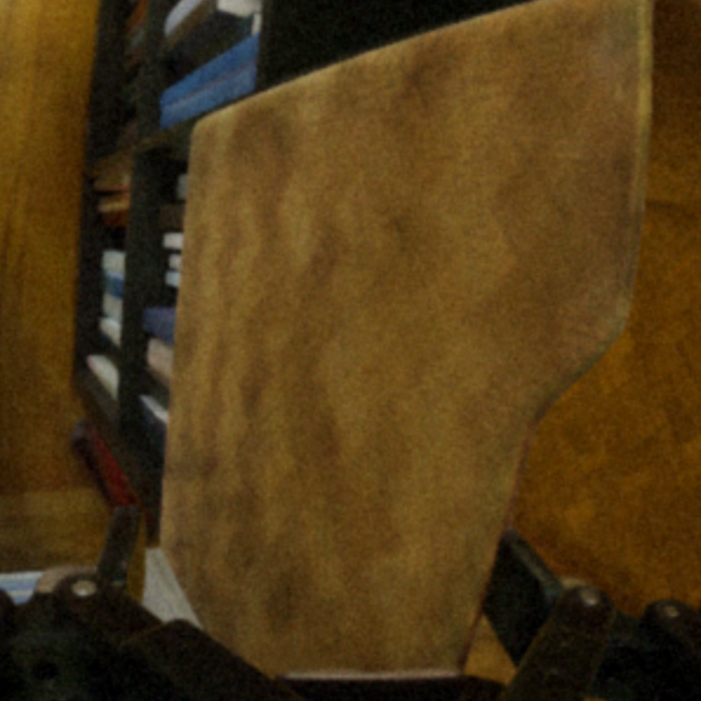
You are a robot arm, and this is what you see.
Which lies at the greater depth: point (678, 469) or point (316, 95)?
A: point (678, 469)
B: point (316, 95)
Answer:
A
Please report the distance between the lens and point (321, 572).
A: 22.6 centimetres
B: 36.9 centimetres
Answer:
A
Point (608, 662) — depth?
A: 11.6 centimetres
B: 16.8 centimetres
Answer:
A
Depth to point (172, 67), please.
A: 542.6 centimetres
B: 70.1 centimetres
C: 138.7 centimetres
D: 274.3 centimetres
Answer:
B
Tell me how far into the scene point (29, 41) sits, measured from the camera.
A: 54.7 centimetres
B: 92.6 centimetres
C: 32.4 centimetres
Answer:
B
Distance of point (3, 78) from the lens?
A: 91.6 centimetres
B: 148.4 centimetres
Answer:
A
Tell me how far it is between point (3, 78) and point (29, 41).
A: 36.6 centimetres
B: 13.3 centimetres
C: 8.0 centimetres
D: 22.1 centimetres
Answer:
C
